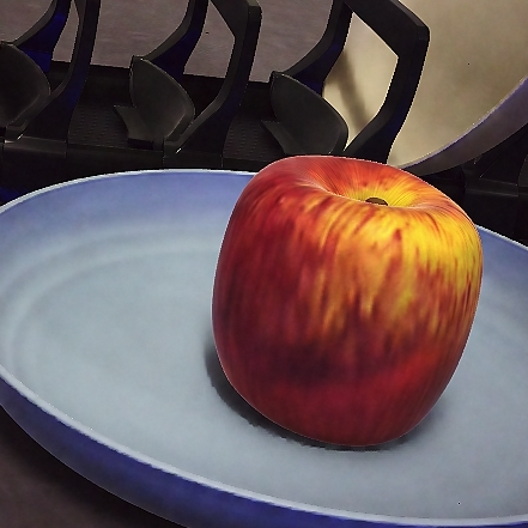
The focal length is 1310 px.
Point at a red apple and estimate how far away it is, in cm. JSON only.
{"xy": [357, 280], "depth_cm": 30.8}
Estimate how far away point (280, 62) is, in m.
0.679
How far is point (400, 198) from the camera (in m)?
0.341
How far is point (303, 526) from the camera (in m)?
0.269
